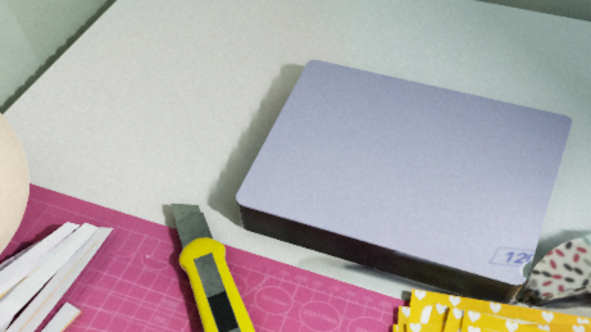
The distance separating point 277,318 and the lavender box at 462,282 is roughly 10.4 centimeters.
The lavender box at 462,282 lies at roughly 28.7 centimeters from the camera.
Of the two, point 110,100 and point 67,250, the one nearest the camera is point 67,250.
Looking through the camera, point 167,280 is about 30.9 centimeters away.
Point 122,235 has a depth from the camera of 32.9 centimeters.
